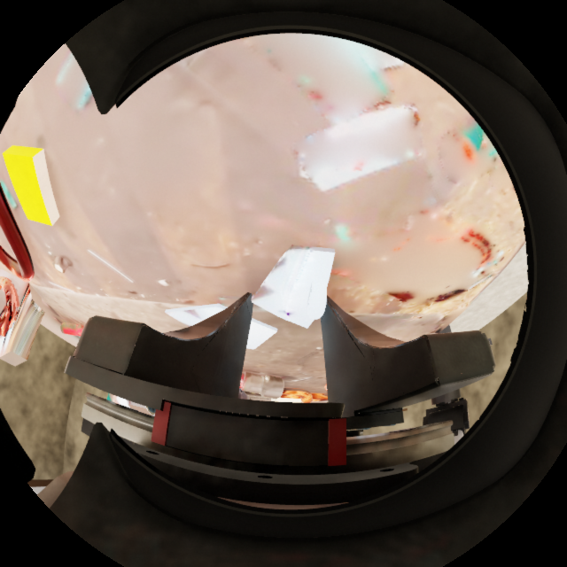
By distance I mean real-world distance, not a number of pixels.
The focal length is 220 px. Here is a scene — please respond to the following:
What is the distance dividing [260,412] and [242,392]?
0.501 metres

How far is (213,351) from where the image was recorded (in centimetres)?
8.0

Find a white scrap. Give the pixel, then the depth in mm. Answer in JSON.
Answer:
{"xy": [306, 297], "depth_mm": 141}

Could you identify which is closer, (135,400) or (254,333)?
(135,400)

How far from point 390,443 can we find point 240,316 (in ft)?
0.326

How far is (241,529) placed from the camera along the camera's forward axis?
0.009 m

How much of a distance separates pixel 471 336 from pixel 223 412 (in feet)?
0.164

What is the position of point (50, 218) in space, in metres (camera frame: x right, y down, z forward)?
(-0.143, -0.040, 0.080)

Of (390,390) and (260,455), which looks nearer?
(260,455)

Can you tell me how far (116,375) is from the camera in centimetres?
3.1

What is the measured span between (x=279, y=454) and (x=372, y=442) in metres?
0.017

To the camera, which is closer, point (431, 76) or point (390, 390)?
point (431, 76)

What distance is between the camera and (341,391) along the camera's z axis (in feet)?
0.297

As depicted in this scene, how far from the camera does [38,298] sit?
7.07 inches

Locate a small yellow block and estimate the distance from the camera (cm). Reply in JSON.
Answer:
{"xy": [42, 212], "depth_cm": 7.4}

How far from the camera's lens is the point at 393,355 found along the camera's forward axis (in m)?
0.048

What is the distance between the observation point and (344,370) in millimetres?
89

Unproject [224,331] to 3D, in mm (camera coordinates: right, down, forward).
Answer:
(-25, 21, 93)

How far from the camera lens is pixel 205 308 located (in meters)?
0.165
